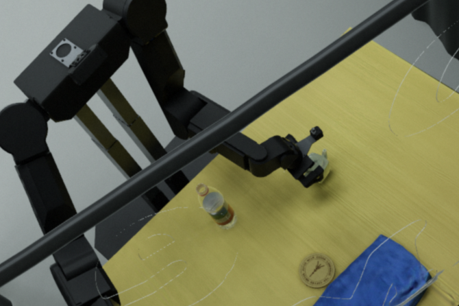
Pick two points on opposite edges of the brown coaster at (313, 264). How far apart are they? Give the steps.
Real size ~ 9.5 cm
Edge pixels: (304, 283), (329, 258)
Size in the image = sqrt((329 - 304)**2 + (283 - 258)**2) = 35 px
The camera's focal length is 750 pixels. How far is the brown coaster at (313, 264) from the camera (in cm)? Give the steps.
Depth = focal length * real size / size in the image = 750 * 9.5 / 35 = 203.6 cm
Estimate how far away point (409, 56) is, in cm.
306.3
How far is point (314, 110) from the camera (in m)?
2.225
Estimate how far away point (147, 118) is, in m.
3.350
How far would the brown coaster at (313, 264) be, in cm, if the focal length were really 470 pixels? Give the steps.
Depth = focal length * real size / size in the image = 470 * 9.5 / 35 = 127.6 cm
